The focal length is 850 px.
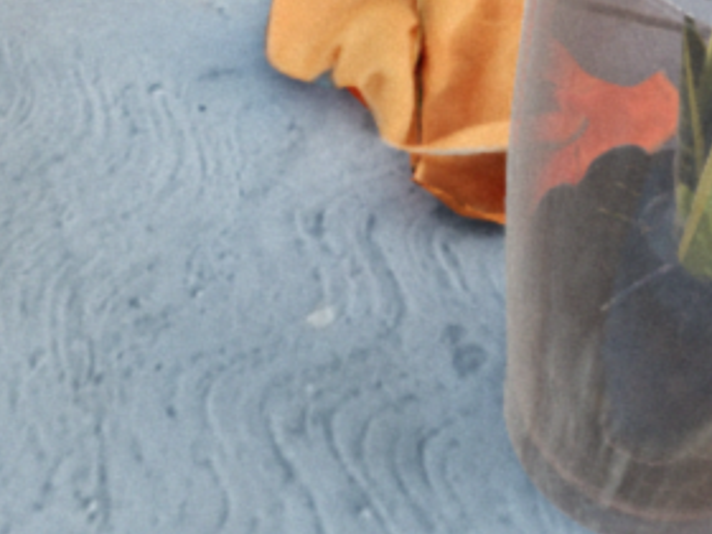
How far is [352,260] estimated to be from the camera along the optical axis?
13.01 inches

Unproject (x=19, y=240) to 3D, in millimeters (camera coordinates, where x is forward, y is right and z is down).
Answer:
(348, -125, -10)

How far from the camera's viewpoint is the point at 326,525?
268mm

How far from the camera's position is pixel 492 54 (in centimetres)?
36.8

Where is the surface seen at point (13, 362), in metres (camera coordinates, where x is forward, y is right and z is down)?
(0.315, -0.115, 0.033)

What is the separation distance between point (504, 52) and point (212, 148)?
5.17 inches

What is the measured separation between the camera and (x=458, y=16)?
15.22 inches

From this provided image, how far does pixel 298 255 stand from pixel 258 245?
0.02 m

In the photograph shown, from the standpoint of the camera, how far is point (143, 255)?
339 millimetres

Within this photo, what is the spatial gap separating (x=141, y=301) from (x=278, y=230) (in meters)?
0.06

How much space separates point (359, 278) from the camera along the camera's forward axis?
32.5 centimetres

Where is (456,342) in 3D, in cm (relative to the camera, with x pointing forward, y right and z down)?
(30.4, 3.7, 2.7)

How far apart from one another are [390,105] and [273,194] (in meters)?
0.06

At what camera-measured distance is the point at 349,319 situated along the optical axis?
0.31 meters

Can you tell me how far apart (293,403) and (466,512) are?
7.0cm

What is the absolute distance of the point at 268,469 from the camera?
282mm

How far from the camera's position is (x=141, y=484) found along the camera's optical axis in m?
0.28

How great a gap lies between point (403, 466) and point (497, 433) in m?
0.03
